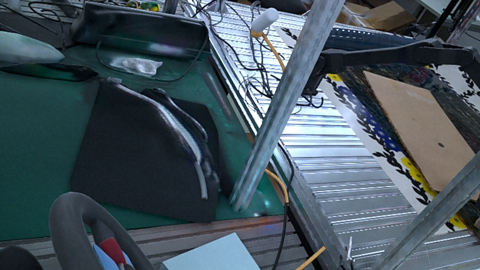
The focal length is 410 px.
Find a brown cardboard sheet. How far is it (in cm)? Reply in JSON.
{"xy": [418, 112], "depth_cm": 136.4}
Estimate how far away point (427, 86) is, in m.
1.590
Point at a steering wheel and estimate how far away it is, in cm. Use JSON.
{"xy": [63, 232], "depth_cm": 36.2}
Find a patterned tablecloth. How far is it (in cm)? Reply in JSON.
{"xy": [347, 104], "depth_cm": 124.2}
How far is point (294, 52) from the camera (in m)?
0.631
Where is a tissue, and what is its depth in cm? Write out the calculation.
Position in the image: (144, 66)
Edges: (122, 63), (156, 68)
Size in the image = sqrt((156 - 122)**2 + (68 - 63)**2) = 34 px
Real size ~ 8.5 cm
Distance from the camera = focal length * real size / size in the image = 410 * 8.5 / 34 = 102.5 cm
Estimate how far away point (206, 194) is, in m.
0.800
